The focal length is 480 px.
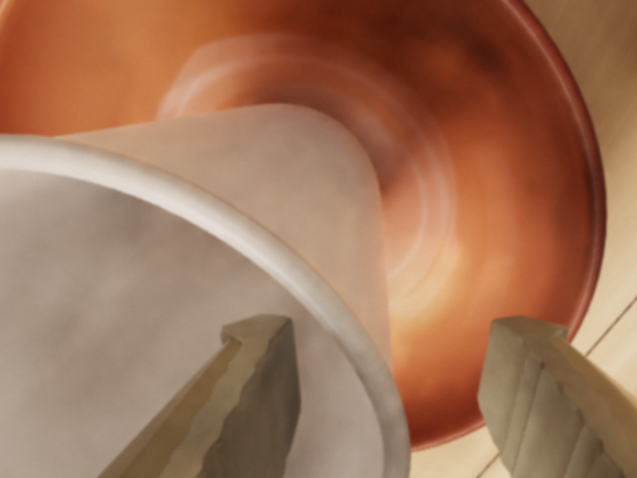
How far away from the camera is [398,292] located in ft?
0.68

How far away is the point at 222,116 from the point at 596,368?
0.10 metres

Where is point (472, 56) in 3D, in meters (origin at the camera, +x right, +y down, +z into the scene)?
(0.046, -0.054, 0.140)

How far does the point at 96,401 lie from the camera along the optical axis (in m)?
0.13

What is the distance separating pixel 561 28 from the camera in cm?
15.2

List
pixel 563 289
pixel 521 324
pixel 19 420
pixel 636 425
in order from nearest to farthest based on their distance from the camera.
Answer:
pixel 636 425
pixel 521 324
pixel 19 420
pixel 563 289

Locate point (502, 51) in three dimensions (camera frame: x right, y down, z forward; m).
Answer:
(0.050, -0.051, 0.128)

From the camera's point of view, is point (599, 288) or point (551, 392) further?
point (599, 288)

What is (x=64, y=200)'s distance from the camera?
0.12 meters

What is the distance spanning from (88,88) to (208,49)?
0.04 meters

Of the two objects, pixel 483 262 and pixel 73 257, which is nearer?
pixel 73 257

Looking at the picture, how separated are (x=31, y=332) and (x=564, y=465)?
124 mm

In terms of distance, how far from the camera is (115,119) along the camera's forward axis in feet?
0.63

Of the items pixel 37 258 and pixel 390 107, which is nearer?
pixel 37 258

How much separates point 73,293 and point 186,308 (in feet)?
0.12

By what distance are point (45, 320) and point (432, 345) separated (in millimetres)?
142

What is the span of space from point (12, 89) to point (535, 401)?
17.7cm

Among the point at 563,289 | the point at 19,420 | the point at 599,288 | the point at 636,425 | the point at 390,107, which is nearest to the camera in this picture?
the point at 636,425

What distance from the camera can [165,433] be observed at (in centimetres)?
7.1

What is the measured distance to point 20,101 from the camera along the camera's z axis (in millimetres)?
170

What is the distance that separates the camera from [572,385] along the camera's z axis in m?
0.08

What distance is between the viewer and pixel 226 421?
7.3 centimetres

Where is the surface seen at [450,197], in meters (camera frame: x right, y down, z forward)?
(0.050, -0.016, 0.179)
